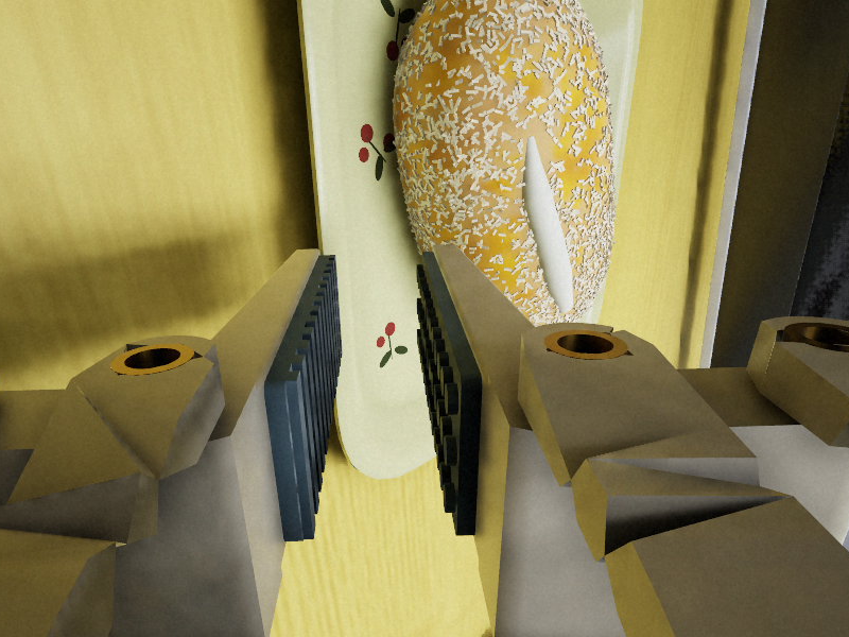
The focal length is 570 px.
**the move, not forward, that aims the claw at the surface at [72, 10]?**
Move the gripper 5.0 centimeters to the left and 4.7 centimeters up.

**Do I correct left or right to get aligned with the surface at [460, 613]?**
Right for the surface at [460, 613].

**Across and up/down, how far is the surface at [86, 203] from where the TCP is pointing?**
Move the gripper 5.2 centimeters to the left and 1.7 centimeters up.

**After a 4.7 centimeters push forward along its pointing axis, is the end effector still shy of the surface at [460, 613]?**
yes

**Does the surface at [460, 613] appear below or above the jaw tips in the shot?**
In the shot, the surface at [460, 613] is below the jaw tips.

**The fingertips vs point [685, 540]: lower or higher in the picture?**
In the picture, the fingertips appear higher than point [685, 540].

